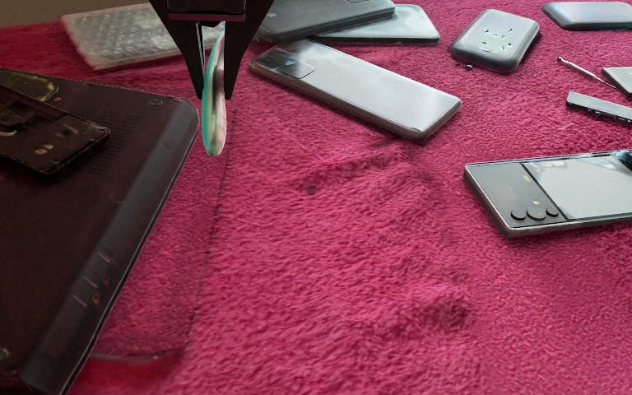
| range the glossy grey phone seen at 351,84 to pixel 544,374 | 28.7cm |
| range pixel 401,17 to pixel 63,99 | 34.7cm |
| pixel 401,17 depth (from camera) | 67.3cm |
